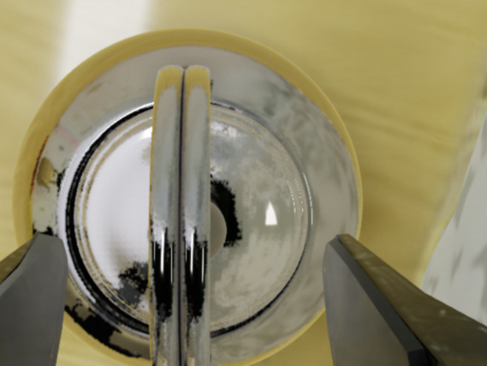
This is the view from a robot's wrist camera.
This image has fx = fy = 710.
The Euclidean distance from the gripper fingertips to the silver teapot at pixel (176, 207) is 20 mm.
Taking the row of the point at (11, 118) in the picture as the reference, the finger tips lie below it.
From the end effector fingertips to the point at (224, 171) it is 83 mm.
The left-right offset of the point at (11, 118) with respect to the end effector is 82 mm to the left.
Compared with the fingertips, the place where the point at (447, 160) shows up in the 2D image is higher.
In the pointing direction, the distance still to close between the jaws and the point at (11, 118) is 135 mm.
